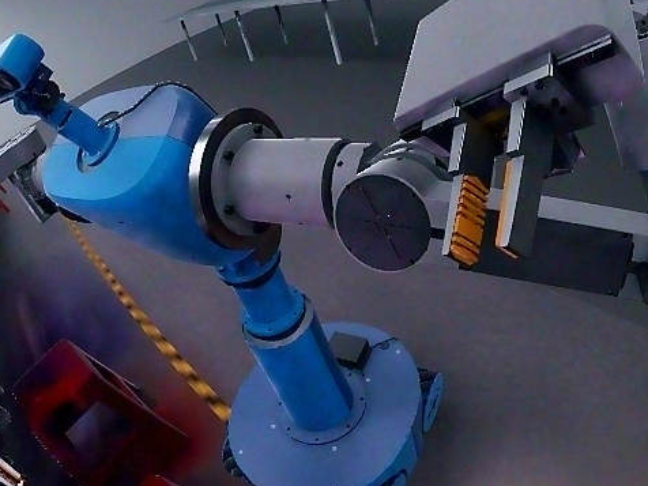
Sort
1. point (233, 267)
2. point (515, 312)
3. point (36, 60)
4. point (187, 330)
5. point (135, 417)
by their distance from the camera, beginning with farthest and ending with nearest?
1. point (187, 330)
2. point (515, 312)
3. point (135, 417)
4. point (233, 267)
5. point (36, 60)

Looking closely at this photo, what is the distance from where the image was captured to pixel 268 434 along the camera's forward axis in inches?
43.88

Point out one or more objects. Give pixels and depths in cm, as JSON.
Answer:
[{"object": "red stool", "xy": [66, 372], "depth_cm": 119.6}]

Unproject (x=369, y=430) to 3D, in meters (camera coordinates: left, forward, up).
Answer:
(-0.114, 1.057, -0.477)

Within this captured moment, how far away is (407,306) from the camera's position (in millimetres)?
1686

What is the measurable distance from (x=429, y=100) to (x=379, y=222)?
137 mm

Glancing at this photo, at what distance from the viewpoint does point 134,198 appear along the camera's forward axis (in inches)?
17.50

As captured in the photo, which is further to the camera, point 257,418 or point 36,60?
point 257,418

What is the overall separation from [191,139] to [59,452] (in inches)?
46.62

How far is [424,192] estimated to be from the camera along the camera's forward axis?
1.039ft

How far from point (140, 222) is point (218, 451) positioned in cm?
117.5

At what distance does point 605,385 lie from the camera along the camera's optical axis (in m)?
1.190

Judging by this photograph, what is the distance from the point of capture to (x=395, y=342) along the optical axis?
1.251 m

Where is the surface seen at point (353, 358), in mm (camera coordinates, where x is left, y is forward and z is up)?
(-80, 1197, -319)

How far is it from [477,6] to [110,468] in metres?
1.545

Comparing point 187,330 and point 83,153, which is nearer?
point 83,153

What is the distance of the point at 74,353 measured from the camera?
125.3 cm

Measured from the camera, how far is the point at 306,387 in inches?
37.68
